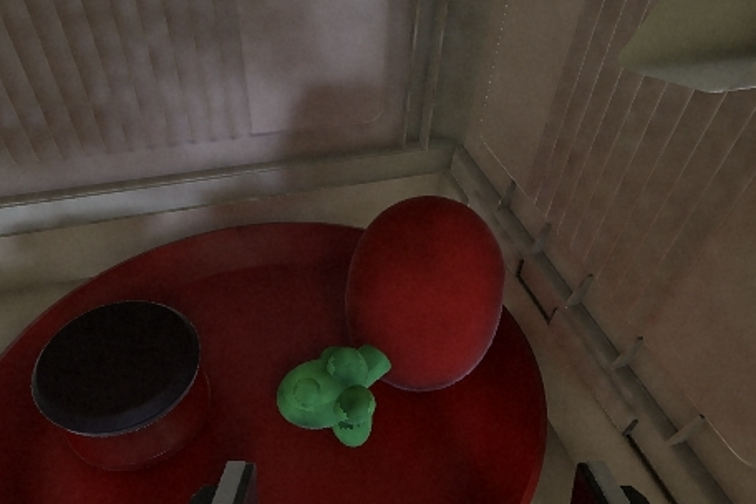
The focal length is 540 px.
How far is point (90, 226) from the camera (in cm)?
30.7
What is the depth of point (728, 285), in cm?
17.6
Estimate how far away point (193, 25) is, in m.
0.258
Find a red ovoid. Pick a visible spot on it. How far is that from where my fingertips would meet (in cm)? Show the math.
Where the fingertips would meet: pixel (411, 457), depth ≈ 15.9 cm
Red ovoid: pixel (451, 294), depth ≈ 21.6 cm
Ahead = object depth − fingertip depth = 21.6 − 15.9 = 5.7 cm
Right of the fingertips ≈ 2.0 cm
Down from the fingertips ≈ -4.7 cm
Total distance = √(ahead² + right² + down²) = √(5.7² + 2.0² + (-4.7)²) = 7.7 cm
